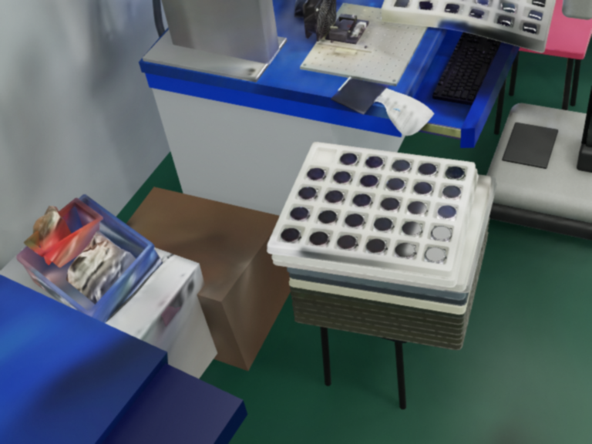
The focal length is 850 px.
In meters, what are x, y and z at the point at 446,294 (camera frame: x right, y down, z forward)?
(0.360, 0.174, 2.036)

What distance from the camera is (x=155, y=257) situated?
2.350 m

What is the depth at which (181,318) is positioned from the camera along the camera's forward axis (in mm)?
2388

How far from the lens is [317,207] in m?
2.106

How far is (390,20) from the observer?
2506mm

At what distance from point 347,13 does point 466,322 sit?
39.48 inches

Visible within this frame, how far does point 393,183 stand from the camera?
2139mm

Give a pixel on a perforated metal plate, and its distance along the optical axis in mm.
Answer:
[395,43], 2442 mm

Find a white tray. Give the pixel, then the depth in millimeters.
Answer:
[516, 38], 2407 millimeters

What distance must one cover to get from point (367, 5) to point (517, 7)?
0.445m

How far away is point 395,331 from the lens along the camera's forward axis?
2.196 m

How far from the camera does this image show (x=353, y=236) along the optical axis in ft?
6.670

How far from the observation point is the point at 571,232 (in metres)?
2.800

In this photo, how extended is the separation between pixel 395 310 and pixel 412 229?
228 millimetres

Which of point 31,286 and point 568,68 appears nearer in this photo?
point 31,286

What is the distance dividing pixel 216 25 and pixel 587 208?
4.269 feet

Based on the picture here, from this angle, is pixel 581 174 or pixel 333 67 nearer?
pixel 333 67

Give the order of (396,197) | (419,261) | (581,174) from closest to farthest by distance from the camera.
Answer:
1. (419,261)
2. (396,197)
3. (581,174)

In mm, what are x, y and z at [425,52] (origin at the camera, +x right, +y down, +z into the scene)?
(368, -481, 2415)
